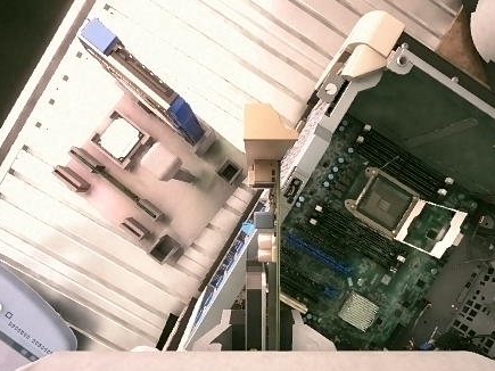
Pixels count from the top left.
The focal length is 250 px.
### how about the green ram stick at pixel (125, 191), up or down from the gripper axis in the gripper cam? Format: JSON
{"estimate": "up"}

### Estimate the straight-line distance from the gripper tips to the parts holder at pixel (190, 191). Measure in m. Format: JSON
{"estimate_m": 0.259}

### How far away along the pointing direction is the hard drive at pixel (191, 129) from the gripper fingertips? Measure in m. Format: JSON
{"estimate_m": 0.160}

